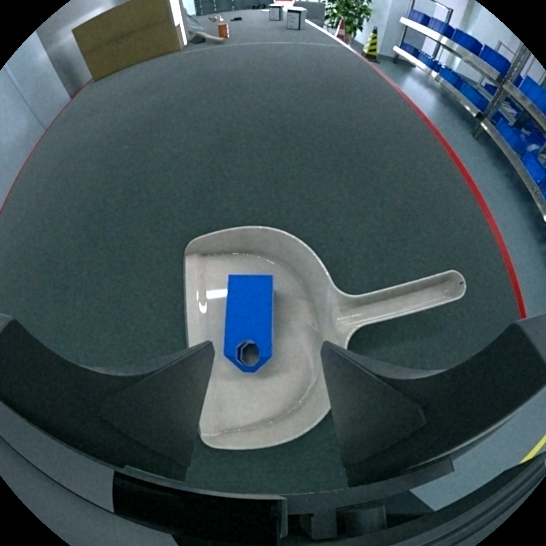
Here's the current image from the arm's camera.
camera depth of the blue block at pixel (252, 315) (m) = 0.214
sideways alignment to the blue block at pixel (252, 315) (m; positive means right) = -0.016
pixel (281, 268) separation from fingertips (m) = 0.160
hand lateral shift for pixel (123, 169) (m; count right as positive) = -0.282
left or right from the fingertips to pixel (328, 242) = right
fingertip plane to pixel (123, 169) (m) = 0.322
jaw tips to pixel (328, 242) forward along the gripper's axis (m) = 0.182
